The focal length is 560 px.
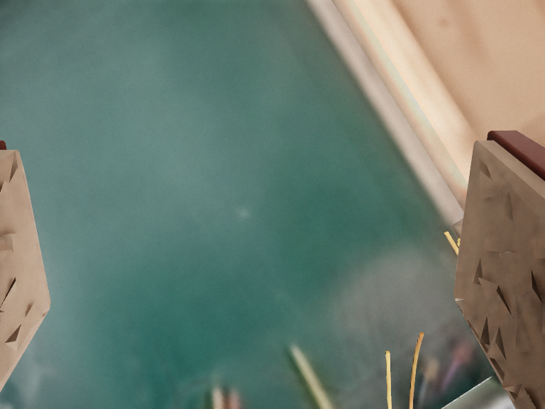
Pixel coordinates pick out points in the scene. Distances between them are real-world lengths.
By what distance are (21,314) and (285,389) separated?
21.0 cm

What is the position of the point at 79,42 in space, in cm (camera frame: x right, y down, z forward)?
(-8.7, -7.3, 25.4)

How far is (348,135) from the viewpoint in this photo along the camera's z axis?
261mm

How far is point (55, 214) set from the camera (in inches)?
9.96

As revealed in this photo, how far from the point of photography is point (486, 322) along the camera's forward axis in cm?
6.4

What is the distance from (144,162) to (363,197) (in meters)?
0.102

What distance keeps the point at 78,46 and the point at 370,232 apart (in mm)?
158

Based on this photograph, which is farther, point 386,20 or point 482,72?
point 482,72

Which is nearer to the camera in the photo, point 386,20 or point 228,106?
point 386,20

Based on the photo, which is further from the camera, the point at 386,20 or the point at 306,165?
the point at 306,165

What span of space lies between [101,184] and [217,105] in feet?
0.209

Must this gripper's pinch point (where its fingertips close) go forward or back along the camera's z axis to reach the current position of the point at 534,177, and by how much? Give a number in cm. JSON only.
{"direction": "back", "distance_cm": 1.6}

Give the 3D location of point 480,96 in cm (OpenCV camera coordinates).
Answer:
(9.6, -5.0, 25.9)

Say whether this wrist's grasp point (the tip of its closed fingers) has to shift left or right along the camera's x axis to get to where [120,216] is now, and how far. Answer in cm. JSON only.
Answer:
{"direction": "left", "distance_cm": 6.6}

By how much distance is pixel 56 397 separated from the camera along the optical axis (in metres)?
0.253

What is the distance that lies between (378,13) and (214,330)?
157 millimetres

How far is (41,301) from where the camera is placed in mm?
71

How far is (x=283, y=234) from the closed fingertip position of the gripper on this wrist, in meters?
0.188

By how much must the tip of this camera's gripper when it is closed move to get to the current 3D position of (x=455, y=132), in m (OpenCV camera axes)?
(0.081, -0.033, 0.168)

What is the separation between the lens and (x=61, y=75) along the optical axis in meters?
0.253

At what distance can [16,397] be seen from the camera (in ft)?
0.826

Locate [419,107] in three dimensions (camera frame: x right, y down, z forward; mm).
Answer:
(63, -41, 239)

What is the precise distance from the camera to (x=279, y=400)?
0.850 ft

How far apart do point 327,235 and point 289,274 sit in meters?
0.025

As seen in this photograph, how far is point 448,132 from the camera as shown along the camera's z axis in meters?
0.239
